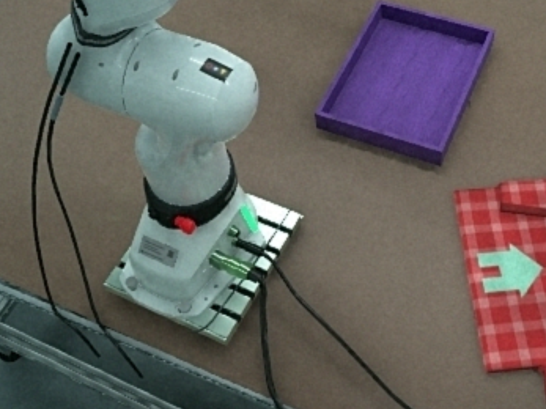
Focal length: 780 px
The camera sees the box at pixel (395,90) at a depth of 1309 millimetres.
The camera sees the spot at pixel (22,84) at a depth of 1433 millimetres.
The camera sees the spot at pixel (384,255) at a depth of 1149 millimetres.
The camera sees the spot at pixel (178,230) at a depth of 1062 millimetres.
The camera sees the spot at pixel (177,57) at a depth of 839 millimetres.
